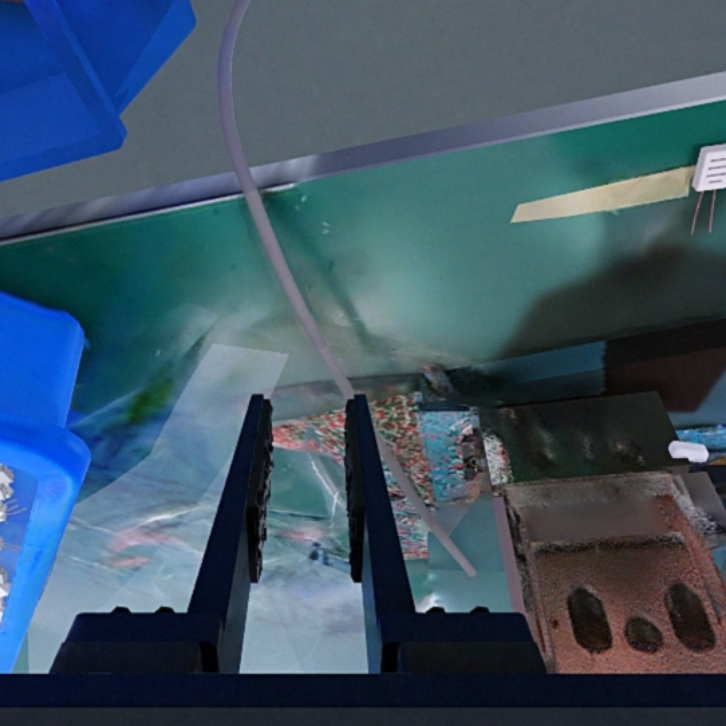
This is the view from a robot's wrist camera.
> Sideways move to line up with the grey cable @ (240, 0), please.
Probably 28 mm left.
> Tell the distance of the fingers tips to pixel (631, 427).
141 mm from the fingertips.
> Give the two-axis move, ignoring depth, that centers the gripper on pixel (469, 494).
Jog 80 mm right and 95 mm down.
> remaining gripper advance to the grey cable @ (240, 0)?
Close to 109 mm.
> how far till the fingertips are even with pixel (469, 494)
88 mm from the fingertips.
> Homework: in the wrist camera image, how far above or below the gripper axis is the grey cable @ (240, 0)?
Jog 128 mm up.
